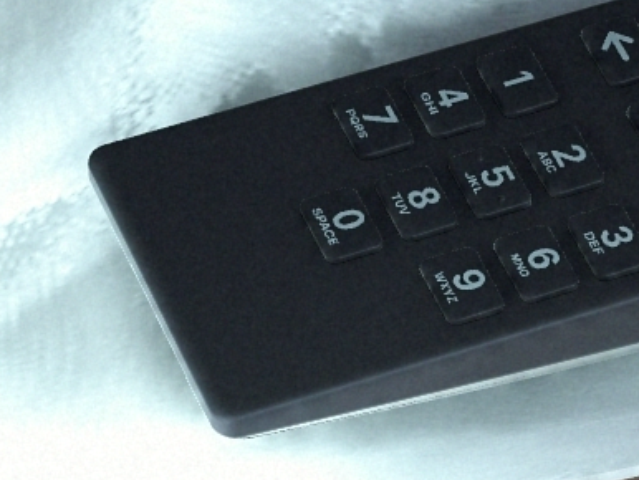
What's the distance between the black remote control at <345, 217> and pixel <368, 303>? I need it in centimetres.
1.2

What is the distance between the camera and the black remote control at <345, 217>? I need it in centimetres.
58.8

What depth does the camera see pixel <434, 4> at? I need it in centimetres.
63.2

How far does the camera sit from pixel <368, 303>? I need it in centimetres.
58.1

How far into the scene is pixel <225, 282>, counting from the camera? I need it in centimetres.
58.3

